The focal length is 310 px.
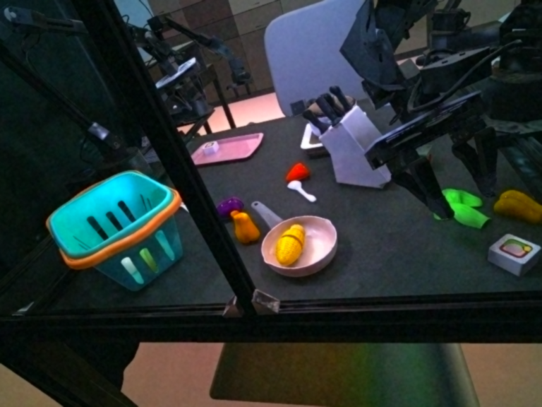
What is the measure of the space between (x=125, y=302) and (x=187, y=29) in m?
0.96

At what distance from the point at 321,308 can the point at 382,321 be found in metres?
0.07

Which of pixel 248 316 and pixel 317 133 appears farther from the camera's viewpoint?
pixel 317 133

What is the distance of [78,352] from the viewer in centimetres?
85.5

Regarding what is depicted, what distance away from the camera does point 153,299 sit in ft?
1.69

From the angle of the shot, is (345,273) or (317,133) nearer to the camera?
(345,273)

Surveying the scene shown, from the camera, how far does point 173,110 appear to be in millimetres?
1329

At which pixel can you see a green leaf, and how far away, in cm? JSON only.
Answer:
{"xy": [469, 201], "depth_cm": 48.1}

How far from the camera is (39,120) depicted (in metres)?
0.87

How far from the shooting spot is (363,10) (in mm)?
389

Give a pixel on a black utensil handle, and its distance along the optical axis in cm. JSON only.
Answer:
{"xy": [321, 104], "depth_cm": 54.2}

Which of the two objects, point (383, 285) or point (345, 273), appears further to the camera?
point (345, 273)

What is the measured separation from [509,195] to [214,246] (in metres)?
0.41

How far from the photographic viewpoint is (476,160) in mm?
393

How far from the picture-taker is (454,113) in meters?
0.39

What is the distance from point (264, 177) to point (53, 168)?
2.063ft

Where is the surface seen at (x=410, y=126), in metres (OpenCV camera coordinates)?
(0.161, -0.089, 0.361)

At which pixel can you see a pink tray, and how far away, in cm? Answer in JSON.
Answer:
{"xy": [238, 147], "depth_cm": 93.3}

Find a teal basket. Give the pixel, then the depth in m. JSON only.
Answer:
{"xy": [100, 203], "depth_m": 0.647}

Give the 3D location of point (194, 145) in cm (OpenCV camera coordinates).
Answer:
(-26.1, -19.6, 106.6)

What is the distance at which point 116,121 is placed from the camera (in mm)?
1088
